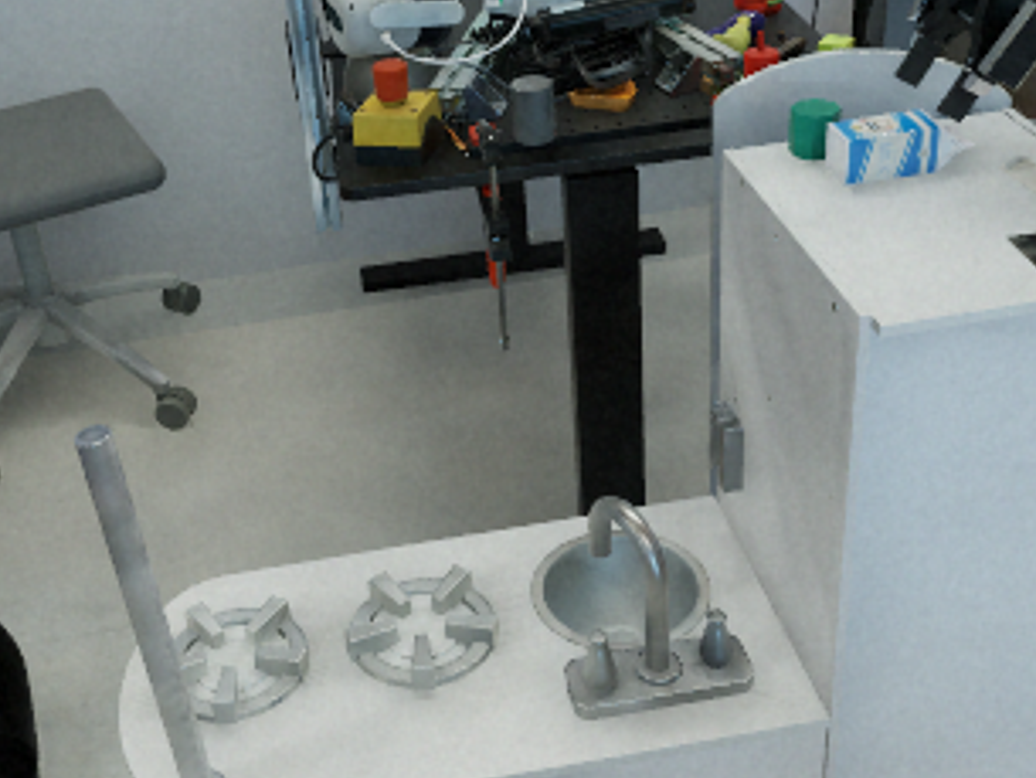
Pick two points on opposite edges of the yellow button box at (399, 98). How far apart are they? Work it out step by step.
Actual size ≈ 11.2 cm
Endpoints: (399, 58), (399, 166)
Size in pixels = 166 − 58 = 108 px
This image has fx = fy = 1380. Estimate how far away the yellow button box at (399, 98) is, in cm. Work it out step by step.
Distance = focal length × actual size / size in pixels = 1380 × 11.2 / 108 = 143.1 cm
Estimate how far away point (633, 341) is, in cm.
165.7
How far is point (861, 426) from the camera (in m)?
0.973
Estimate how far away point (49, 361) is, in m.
2.596
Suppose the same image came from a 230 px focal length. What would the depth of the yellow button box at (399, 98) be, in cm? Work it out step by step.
Distance = focal length × actual size / size in pixels = 230 × 11.2 / 108 = 23.9 cm
